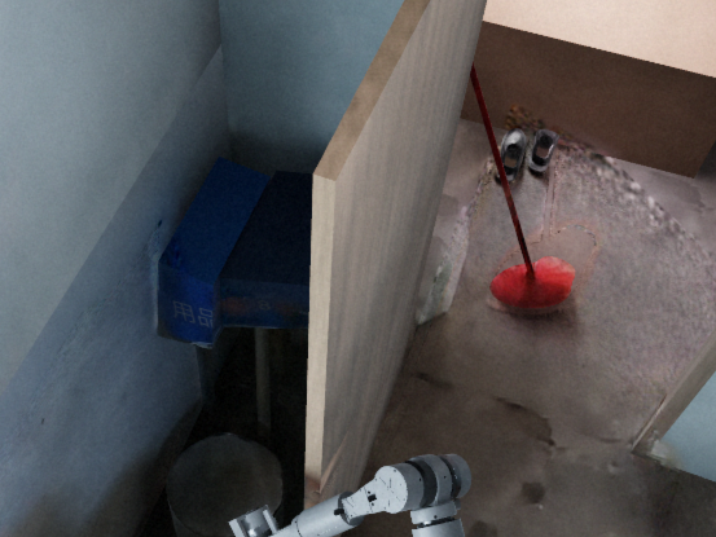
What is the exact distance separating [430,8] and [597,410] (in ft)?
7.10

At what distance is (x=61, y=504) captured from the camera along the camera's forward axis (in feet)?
7.20

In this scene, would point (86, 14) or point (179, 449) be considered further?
point (179, 449)

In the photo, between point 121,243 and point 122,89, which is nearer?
point 122,89

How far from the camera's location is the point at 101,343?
213.5cm

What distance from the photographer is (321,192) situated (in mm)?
1144

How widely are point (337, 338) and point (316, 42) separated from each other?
90.0 cm

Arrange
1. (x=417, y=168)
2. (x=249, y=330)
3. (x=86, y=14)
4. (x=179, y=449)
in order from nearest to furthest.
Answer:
(x=86, y=14)
(x=417, y=168)
(x=179, y=449)
(x=249, y=330)

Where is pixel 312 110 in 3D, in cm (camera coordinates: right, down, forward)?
(-11.0, -38.2, 236.1)

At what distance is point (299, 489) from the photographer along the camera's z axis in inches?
117.53

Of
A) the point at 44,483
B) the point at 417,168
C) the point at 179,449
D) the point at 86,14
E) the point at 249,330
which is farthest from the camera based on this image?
the point at 249,330

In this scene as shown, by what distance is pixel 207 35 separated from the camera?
2179 millimetres

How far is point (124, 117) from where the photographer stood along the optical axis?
6.176 ft

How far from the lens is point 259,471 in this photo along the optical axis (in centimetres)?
270.3

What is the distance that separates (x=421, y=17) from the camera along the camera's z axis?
128.0 cm

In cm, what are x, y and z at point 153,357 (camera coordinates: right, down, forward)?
(-52.4, 22.8, 249.9)

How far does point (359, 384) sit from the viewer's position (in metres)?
2.00

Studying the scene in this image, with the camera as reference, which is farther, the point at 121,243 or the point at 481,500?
the point at 481,500

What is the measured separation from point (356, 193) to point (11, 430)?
0.95m

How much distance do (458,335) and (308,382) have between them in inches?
70.80

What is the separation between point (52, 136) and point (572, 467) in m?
2.07

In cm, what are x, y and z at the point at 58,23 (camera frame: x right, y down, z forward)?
(-47.0, -38.4, 151.9)

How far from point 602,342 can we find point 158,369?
5.133ft
